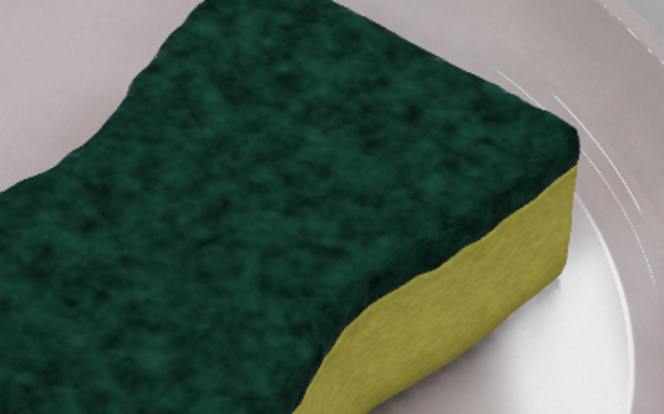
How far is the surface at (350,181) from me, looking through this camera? That's 63.4 cm.
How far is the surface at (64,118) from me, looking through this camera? That's 68.2 cm.
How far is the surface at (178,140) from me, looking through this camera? That's 63.8 cm.
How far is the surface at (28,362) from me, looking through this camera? That's 60.8 cm.
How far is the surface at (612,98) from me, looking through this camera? That's 68.1 cm.
